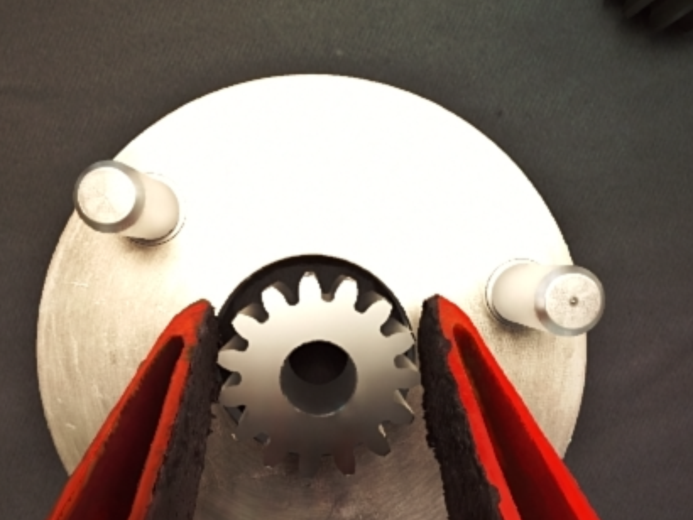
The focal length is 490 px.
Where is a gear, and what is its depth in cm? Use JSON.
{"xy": [266, 402], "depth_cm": 10.0}
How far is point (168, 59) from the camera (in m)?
0.126
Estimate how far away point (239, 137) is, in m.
0.119
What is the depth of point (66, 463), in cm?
12.3
